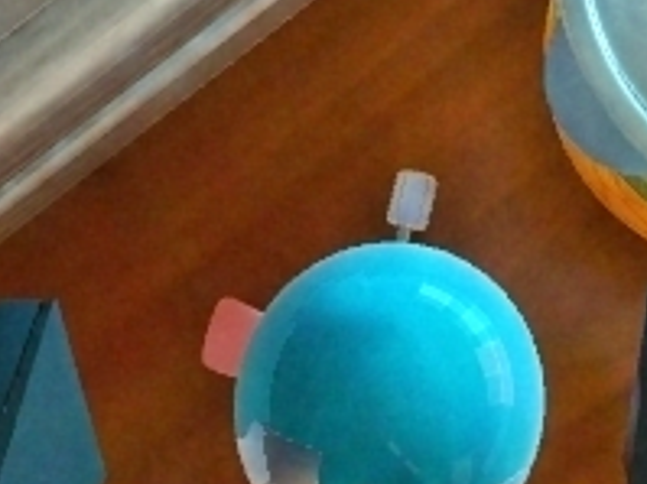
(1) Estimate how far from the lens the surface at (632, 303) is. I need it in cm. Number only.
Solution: 20.7
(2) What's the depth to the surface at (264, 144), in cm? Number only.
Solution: 21.5
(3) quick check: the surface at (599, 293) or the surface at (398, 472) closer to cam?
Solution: surface at (398, 472)
